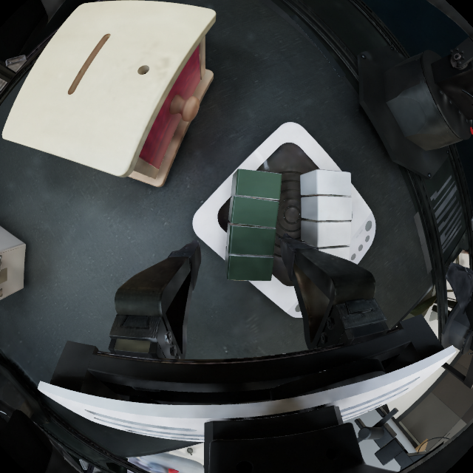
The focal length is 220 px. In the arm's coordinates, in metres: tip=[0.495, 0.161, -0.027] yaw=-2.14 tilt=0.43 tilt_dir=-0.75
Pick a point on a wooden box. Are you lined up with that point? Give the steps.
Wooden box: at (97, 48)
Spot straight below the gripper: (237, 241)
Offset right in the picture: about -0.106 m
Offset up in the picture: about 0.164 m
Picture right, in the arm's axes = (cos(yaw), sin(yaw)) = (cos(-2.14), sin(-2.14)) = (-0.539, -0.842)
Picture up, in the arm's axes = (-sin(yaw), cos(yaw)) = (0.842, -0.539)
Move = offset right * picture right + offset up * picture up = -0.106 * (-0.539, -0.842) + 0.164 * (0.842, -0.539) = (0.195, 0.001) m
Target = tip + move = (0.495, 0.161) + (0.195, 0.001) = (0.690, 0.162) m
Length of the move = sqrt(0.195^2 + 0.001^2) = 0.195 m
Lined up (within 0.02 m)? 0.195 >= 0.02, so no
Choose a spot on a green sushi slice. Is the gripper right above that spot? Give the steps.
Green sushi slice: at (252, 213)
Spot straight below the gripper: (237, 241)
Offset right in the picture: about 0.013 m
Offset up in the picture: about 0.021 m
Picture right, in the arm's axes = (cos(yaw), sin(yaw)) = (cos(-2.14), sin(-2.14)) = (-0.539, -0.842)
Picture up, in the arm's axes = (-sin(yaw), cos(yaw)) = (0.842, -0.539)
Move = offset right * picture right + offset up * picture up = 0.013 * (-0.539, -0.842) + 0.021 * (0.842, -0.539) = (0.011, -0.022) m
Target = tip + move = (0.495, 0.161) + (0.011, -0.022) = (0.506, 0.139) m
Length of the move = sqrt(0.011^2 + (-0.022)^2) = 0.025 m
Lined up (within 0.02 m)? 0.025 >= 0.02, so no
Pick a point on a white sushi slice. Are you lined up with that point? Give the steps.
White sushi slice: at (321, 235)
Spot straight below the gripper: (237, 241)
Offset right in the picture: about 0.073 m
Offset up in the picture: about 0.001 m
Picture right, in the arm's axes = (cos(yaw), sin(yaw)) = (cos(-2.14), sin(-2.14)) = (-0.539, -0.842)
Picture up, in the arm's axes = (-sin(yaw), cos(yaw)) = (0.842, -0.539)
Move = offset right * picture right + offset up * picture up = 0.073 * (-0.539, -0.842) + 0.001 * (0.842, -0.539) = (-0.039, -0.062) m
Target = tip + move = (0.495, 0.161) + (-0.039, -0.062) = (0.456, 0.099) m
Length of the move = sqrt((-0.039)^2 + (-0.062)^2) = 0.073 m
Lined up (within 0.02 m)? 0.073 >= 0.02, so no
